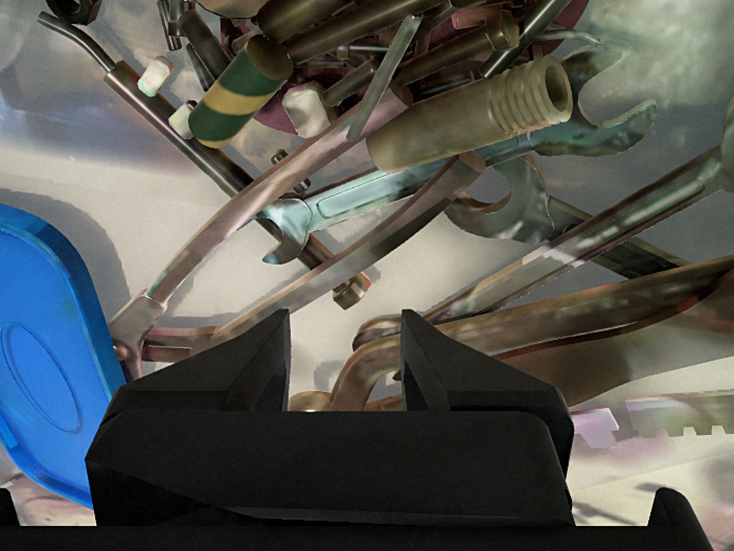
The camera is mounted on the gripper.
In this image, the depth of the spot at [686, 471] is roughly 0.31 m.
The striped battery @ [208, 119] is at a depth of 0.21 m.
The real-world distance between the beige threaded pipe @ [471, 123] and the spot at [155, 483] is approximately 0.12 m.
